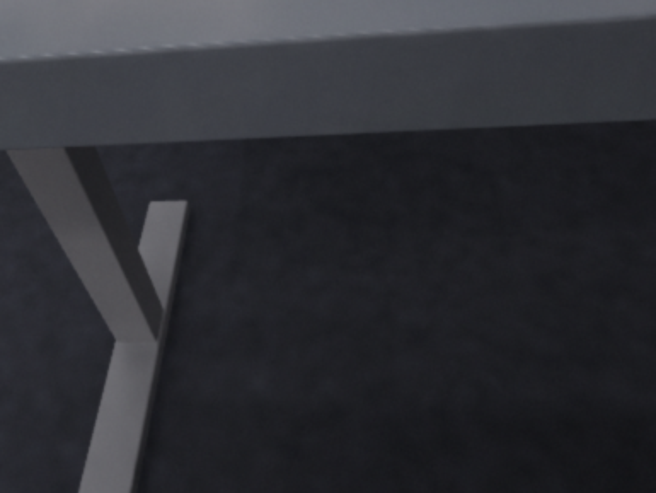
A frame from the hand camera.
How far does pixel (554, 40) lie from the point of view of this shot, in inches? 5.0
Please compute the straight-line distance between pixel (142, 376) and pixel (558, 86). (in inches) 33.6
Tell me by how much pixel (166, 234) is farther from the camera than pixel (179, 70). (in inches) 37.3
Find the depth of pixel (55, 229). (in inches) 27.7
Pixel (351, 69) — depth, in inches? 5.1
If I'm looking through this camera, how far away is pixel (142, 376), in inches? 34.5
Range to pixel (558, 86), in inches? 5.3
